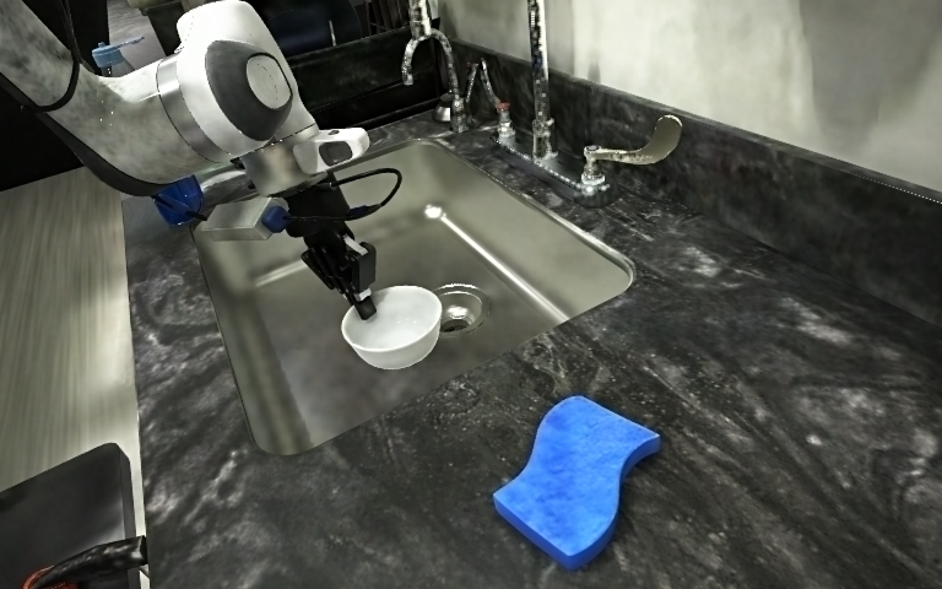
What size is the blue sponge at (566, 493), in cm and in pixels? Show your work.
Actual size ≈ 10.9 cm
Edge pixels: (534, 543), (619, 414)
Size in the image = √((619 − 534)² + (543 − 414)²) = 154 px
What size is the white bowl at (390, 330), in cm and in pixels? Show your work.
Actual size ≈ 11.5 cm
Edge pixels: (342, 327), (440, 327)
Size in the image = 440 − 342 = 98 px
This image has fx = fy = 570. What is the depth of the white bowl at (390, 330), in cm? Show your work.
Distance from the camera = focal length × actual size / size in the image = 570 × 11.5 / 98 = 66.9 cm
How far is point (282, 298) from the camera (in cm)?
88.2
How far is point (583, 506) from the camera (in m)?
0.358
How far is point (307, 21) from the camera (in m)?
0.884
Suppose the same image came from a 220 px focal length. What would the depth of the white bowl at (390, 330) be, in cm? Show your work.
Distance from the camera = focal length × actual size / size in the image = 220 × 11.5 / 98 = 25.8 cm
